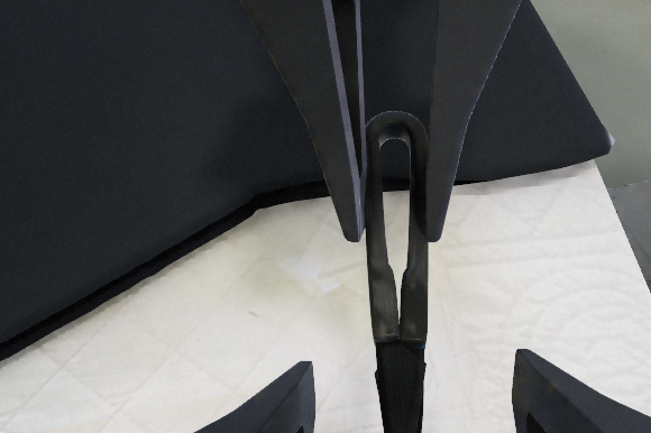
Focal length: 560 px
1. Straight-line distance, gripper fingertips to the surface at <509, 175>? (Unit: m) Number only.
0.148
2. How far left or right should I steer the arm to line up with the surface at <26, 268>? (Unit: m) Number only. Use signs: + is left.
0.157
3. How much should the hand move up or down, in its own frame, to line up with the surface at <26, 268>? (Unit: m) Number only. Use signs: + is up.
-0.023
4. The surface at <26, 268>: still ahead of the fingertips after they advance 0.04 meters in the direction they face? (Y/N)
Y.
